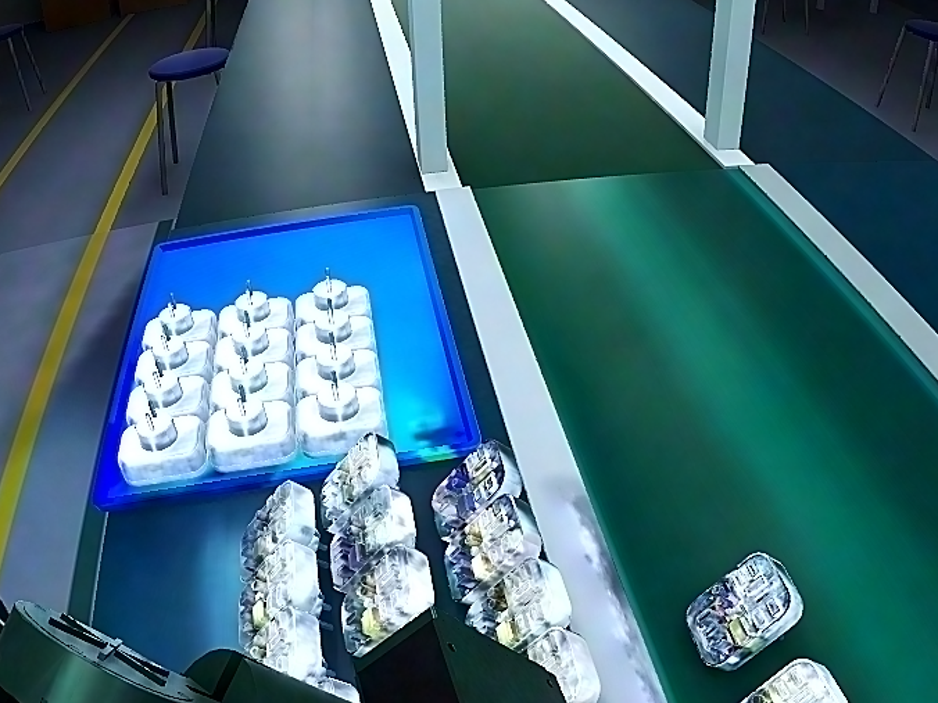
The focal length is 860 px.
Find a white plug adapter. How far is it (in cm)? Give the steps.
Pixel: (243, 437)
Edge pixels: (243, 388), (255, 467)
Apparent span = √((255 − 243)² + (467 − 388)²) = 80 px
True span ≈ 7.1 cm
Depth = focal length × true span / apparent span = 860 × 7.1 / 80 = 76.3 cm
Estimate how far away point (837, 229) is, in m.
1.127
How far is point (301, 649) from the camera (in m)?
0.526
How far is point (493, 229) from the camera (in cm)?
110.5
